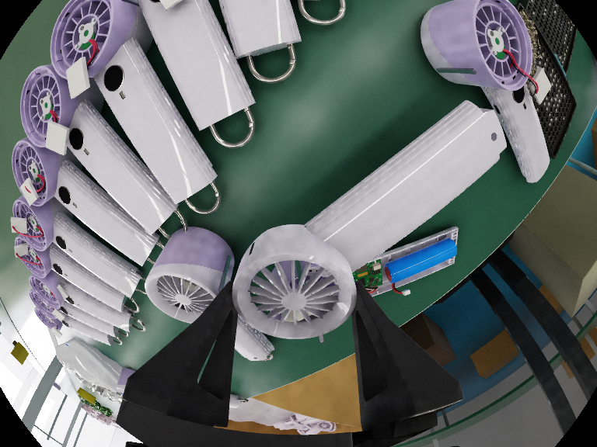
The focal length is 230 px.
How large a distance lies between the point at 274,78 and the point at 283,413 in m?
0.92

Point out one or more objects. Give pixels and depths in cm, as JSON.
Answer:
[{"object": "white fan cover shell", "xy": [411, 173], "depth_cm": 9.7}]

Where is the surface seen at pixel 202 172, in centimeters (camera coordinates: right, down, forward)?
(-6.3, -3.3, 14.2)

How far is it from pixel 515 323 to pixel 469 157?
0.66 m

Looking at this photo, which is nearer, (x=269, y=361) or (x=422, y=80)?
(x=422, y=80)

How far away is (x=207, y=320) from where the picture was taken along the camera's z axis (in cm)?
8.5

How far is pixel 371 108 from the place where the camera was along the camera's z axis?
0.14 meters

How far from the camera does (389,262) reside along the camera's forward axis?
0.18 metres

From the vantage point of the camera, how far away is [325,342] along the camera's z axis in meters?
0.26

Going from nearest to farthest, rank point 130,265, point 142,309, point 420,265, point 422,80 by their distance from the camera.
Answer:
point 422,80
point 420,265
point 130,265
point 142,309

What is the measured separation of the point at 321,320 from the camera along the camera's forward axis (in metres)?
0.13

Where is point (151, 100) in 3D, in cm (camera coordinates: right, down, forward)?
(-8.9, -7.5, 10.9)

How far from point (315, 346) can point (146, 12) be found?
357 millimetres

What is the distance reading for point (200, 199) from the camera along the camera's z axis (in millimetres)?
175

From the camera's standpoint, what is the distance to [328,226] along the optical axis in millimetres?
112

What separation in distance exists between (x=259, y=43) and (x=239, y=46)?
12mm

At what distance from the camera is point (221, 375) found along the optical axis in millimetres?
94

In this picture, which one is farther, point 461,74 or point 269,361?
point 269,361
